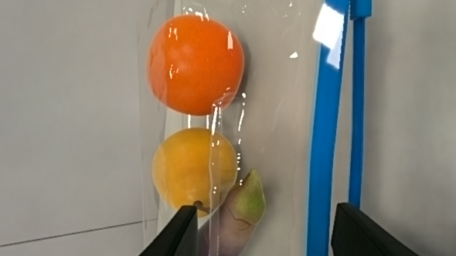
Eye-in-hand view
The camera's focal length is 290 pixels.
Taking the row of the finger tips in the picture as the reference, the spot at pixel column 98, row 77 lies above it.
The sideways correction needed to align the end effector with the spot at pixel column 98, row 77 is 201 mm to the left.
